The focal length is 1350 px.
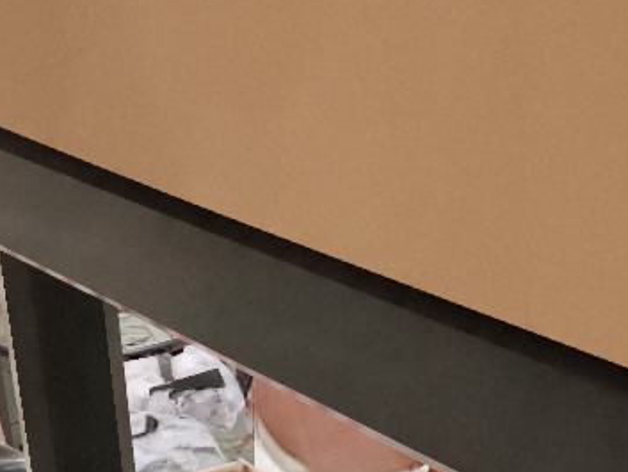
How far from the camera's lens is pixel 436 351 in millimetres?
151

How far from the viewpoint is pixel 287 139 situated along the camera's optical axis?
0.507 feet

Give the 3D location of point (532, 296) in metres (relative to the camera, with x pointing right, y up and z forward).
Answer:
(0.021, -0.006, 0.131)

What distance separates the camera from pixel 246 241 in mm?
176

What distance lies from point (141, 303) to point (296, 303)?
39 mm

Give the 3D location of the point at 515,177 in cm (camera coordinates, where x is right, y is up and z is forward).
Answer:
(1.9, 0.6, 12.8)

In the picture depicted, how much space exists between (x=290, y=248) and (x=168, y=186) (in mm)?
20

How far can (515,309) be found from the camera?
133 millimetres

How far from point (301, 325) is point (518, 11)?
0.203ft

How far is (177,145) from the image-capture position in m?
0.174

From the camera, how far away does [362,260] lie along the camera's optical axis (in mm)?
150

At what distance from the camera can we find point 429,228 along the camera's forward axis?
0.140 m

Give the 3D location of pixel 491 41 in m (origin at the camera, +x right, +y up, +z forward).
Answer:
(0.016, 0.018, 0.125)

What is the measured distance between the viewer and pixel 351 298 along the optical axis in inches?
6.33

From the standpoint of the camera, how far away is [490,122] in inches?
5.05
